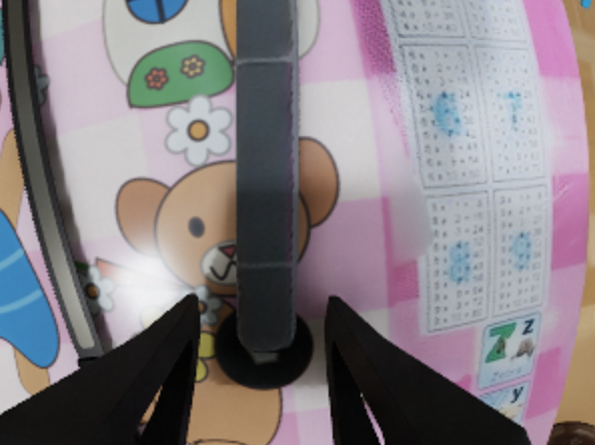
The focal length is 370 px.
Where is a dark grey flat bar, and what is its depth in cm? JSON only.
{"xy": [267, 57], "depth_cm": 10.3}
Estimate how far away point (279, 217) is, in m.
0.12
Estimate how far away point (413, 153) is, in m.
0.11
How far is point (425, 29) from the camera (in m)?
0.10
